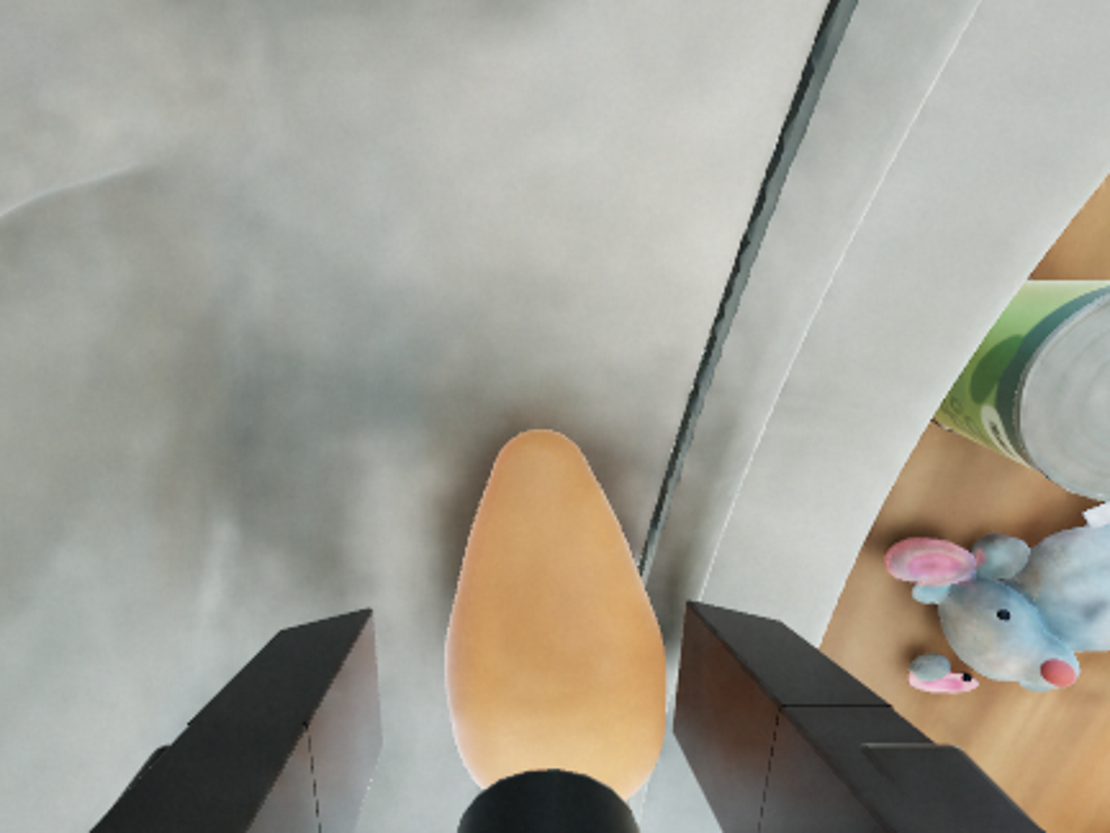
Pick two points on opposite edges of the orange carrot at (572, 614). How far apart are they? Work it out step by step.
True size ≈ 2.9 cm
Opposite edges: (452, 614), (654, 614)
Size in pixels = 654 - 452 = 202 px
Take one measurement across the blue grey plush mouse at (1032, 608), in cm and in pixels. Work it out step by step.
True size ≈ 4.1 cm
Opposite edges: (1020, 540), (1047, 691)
Size in pixels = sqrt((1047 - 1020)^2 + (691 - 540)^2) = 153 px
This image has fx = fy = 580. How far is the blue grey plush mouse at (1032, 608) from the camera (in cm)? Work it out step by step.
Distance from the camera = focal length * true size / size in pixels = 580 * 4.1 / 153 = 15.5 cm
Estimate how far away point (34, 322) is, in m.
0.068
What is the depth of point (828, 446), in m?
0.097
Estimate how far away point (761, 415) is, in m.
0.084
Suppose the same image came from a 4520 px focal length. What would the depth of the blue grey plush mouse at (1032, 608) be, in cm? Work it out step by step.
Distance from the camera = focal length * true size / size in pixels = 4520 * 4.1 / 153 = 121.1 cm
